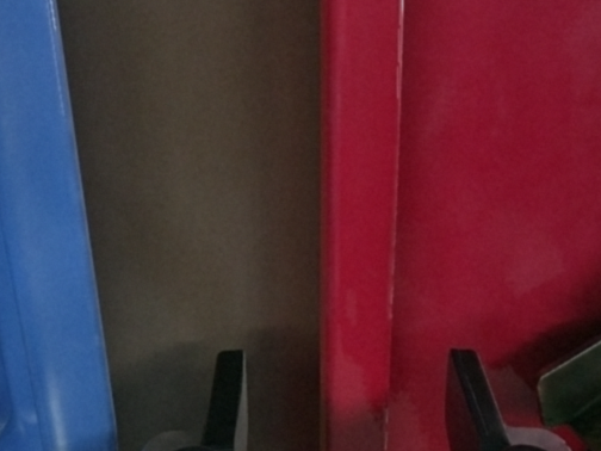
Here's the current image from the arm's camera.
What is the depth value of the surface at column 594, row 235 (centimeters)? Digits only.
Answer: 21.0
Tell me the distance from the camera to the surface at column 556, row 99. I need it in centimeters. Digits only.
Answer: 19.1
What's the camera depth reading for the surface at column 290, row 204 (centimeters)? Digits only.
Answer: 18.6
How far away does the surface at column 7, row 443 sit from the point where this was shot (centimeters)? Digits only.
Answer: 17.7
In this picture, how far from the camera is the surface at column 5, row 252 (centimeters)? Digits only.
Answer: 13.9
